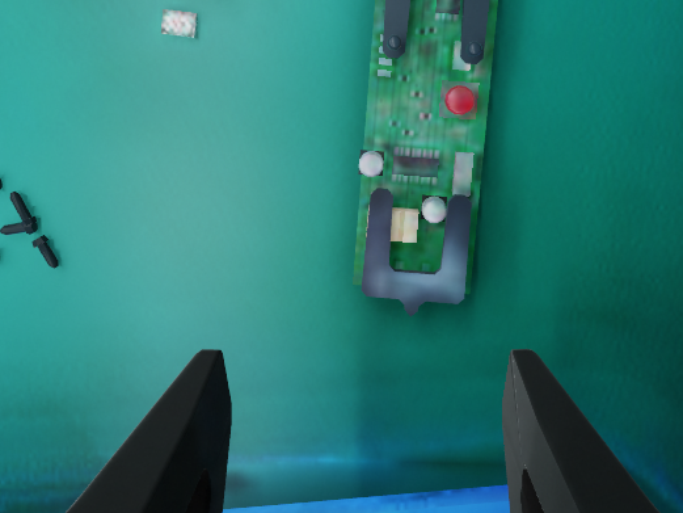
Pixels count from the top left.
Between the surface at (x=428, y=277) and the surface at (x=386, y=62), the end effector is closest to the surface at (x=428, y=277).
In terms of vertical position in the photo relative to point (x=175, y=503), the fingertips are further up.
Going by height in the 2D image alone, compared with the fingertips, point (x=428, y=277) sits higher.
